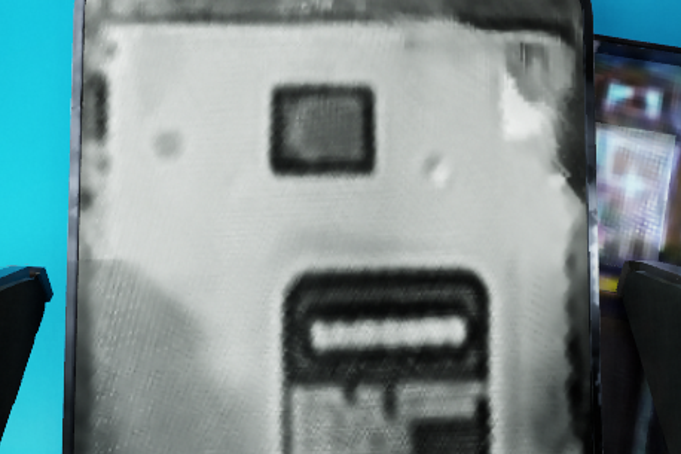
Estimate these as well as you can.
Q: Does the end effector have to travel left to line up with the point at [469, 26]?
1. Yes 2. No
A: 2.
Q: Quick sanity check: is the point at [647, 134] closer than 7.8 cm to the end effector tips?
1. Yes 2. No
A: 1.
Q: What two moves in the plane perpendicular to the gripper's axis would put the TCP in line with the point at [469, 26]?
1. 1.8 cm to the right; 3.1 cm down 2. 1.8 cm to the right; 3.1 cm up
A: 2.
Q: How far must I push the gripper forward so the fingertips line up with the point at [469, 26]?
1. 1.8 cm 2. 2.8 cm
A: 1.
